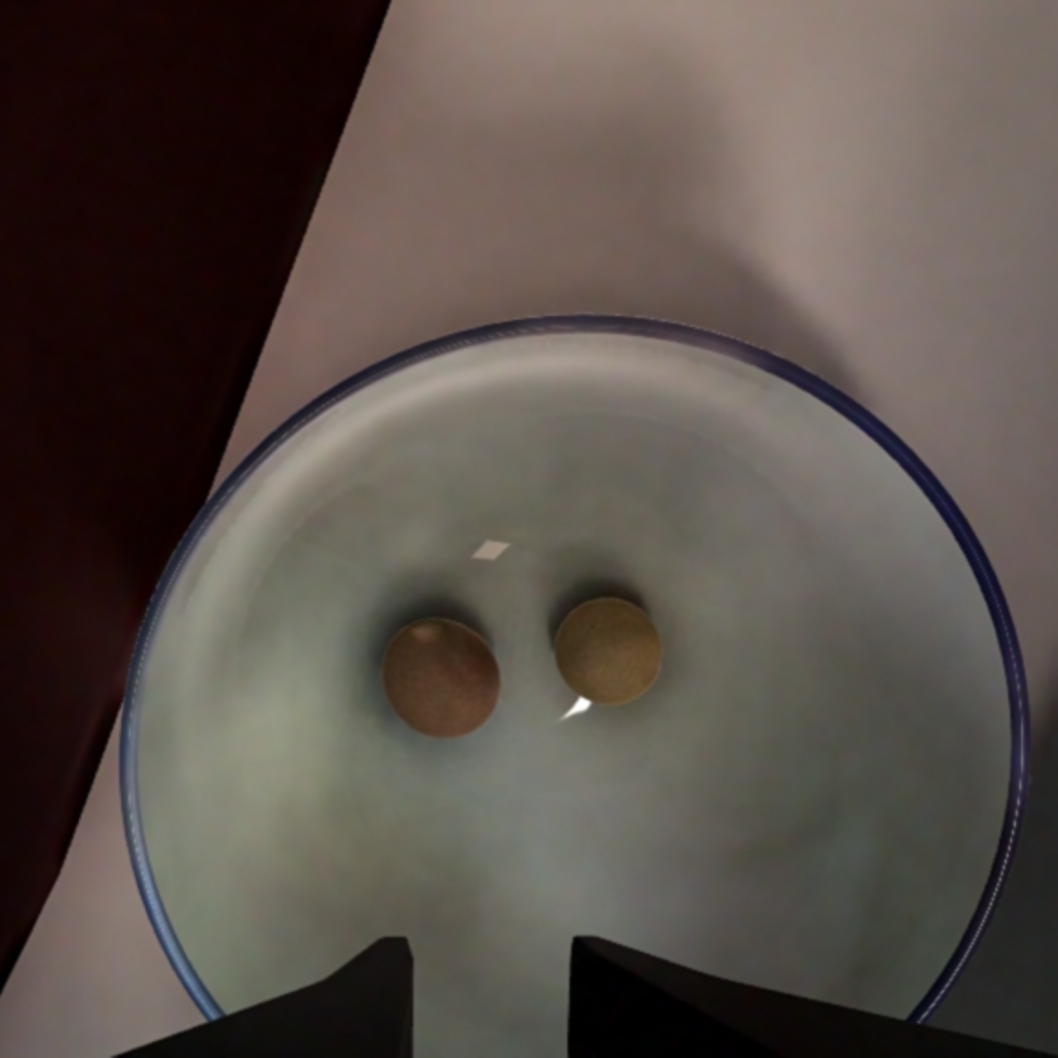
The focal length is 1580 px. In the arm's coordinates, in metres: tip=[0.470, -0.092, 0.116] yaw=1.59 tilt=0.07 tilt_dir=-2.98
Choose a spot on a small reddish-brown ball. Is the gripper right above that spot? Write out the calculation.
Small reddish-brown ball: pixel (454, 673)
Spot straight below the gripper: (437, 695)
Gap right in the image ≈ 0.003 m
Gap up in the image ≈ 0.004 m
Image right, in the arm's axes = (cos(yaw), sin(yaw)) = (cos(1.59), sin(1.59)) = (-0.019, 1.000)
Image up, in the arm's axes = (-sin(yaw), cos(yaw)) = (-1.000, -0.019)
Move = gap right × image right + gap up × image up = 0.003 × (-0.019, 1.000) + 0.004 × (-1.000, -0.019) = (-0.004, 0.003) m
Target = tip + move = (0.470, -0.092) + (-0.004, 0.003) = (0.466, -0.089) m
Distance to move = √((-0.004)² + 0.003²) = 0.005 m
Lined up (within 0.02 m)? 0.005 < 0.02, so yes
